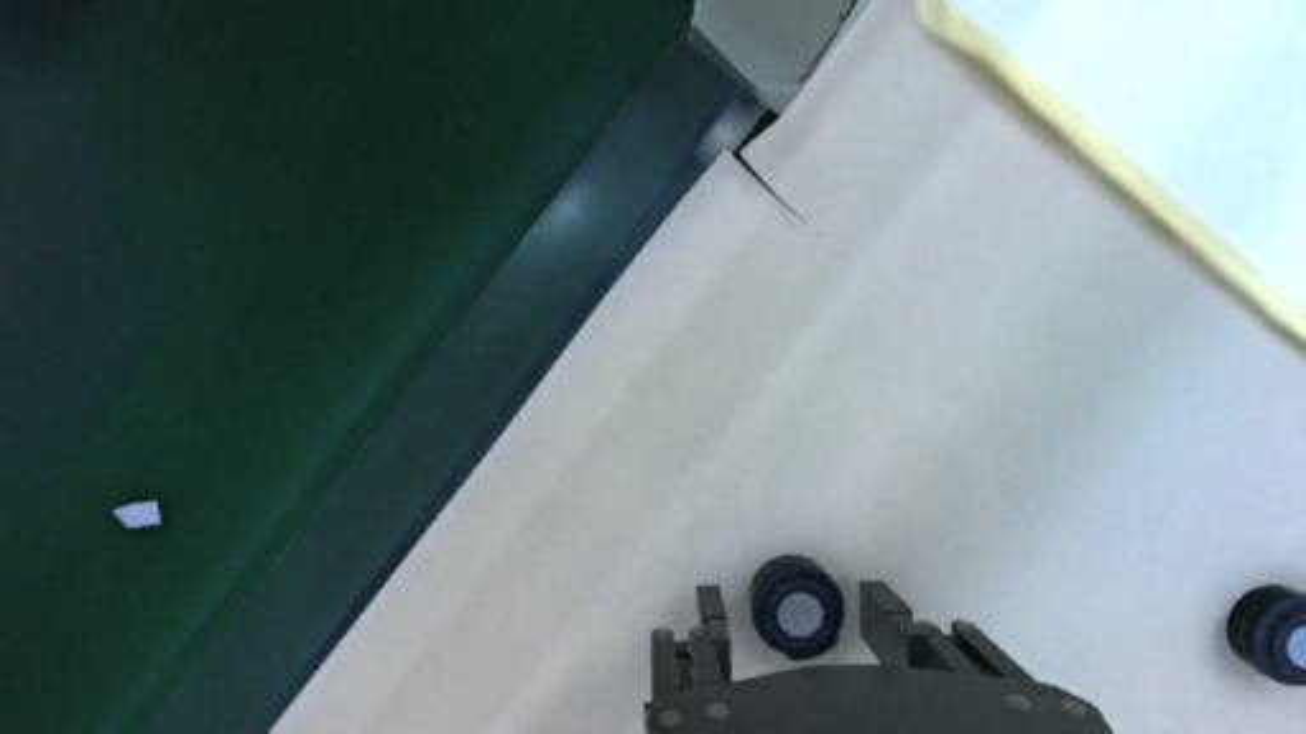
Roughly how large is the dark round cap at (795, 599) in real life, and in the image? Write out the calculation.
Real size ≈ 3.3 cm
Opposite edges: (795, 555), (795, 662)
Size in the image = 662 - 555 = 107 px
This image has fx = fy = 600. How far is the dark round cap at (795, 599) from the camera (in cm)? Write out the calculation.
Depth = focal length * real size / size in the image = 600 * 3.3 / 107 = 18.5 cm
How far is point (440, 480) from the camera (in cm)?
19.6
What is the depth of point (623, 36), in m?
0.194
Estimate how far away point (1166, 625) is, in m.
0.198
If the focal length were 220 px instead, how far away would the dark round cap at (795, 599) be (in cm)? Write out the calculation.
Depth = focal length * real size / size in the image = 220 * 3.3 / 107 = 6.8 cm
